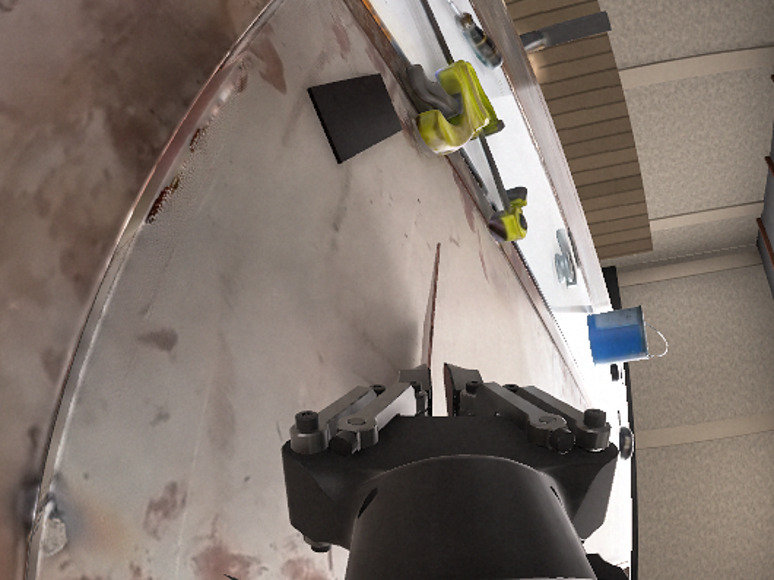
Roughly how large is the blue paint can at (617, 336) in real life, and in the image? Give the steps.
Actual span ~ 15.3 cm
Edge pixels: (613, 309), (622, 362)
Apparent span = sqrt((622 - 613)**2 + (362 - 309)**2) = 54 px
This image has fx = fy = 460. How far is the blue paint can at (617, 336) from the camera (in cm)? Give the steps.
Distance from the camera = focal length * actual span / apparent span = 460 * 15.3 / 54 = 130.3 cm
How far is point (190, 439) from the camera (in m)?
0.153
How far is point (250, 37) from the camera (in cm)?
21.4
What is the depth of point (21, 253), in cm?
10.1
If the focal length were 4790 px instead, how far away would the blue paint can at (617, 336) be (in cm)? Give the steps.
Distance from the camera = focal length * actual span / apparent span = 4790 * 15.3 / 54 = 1357.2 cm
